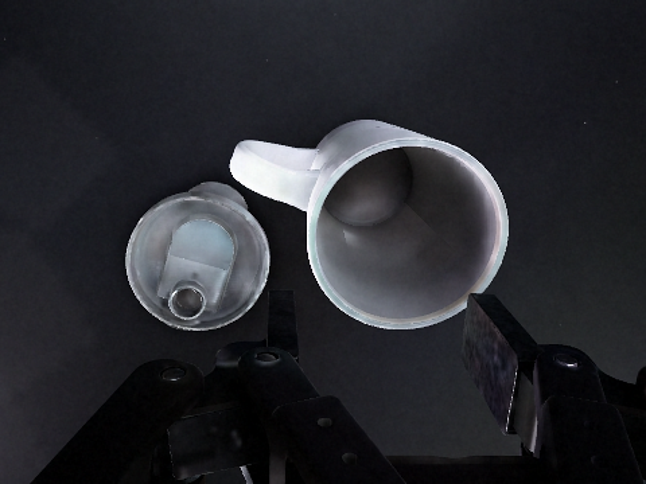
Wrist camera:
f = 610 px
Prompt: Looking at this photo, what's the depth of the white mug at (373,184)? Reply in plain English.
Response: The image puts the white mug at (373,184) at a depth of 14.8in.

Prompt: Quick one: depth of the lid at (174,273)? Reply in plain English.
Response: From where the picture was taken, the lid at (174,273) is about 14.8in away.

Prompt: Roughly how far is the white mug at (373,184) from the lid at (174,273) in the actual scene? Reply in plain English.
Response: The white mug at (373,184) and the lid at (174,273) are 5.3in apart.

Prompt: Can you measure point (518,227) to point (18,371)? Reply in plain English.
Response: distance from point (518,227) to point (18,371) is roughly 13.5in

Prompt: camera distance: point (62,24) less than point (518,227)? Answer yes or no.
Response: yes

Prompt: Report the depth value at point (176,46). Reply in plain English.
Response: In camera coordinates, point (176,46) has a depth of 13.6in.

